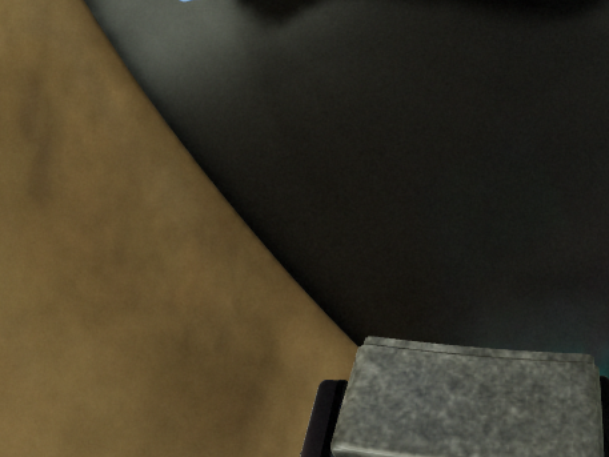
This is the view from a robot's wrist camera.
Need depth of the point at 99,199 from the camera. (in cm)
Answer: roughly 15.6 centimetres
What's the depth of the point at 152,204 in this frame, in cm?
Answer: roughly 17.4 centimetres
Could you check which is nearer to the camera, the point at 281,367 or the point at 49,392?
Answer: the point at 49,392
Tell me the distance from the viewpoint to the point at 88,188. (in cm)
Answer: roughly 15.4 centimetres
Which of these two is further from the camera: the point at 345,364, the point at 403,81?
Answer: the point at 345,364
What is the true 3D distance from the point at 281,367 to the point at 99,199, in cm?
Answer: roughly 9.8 centimetres
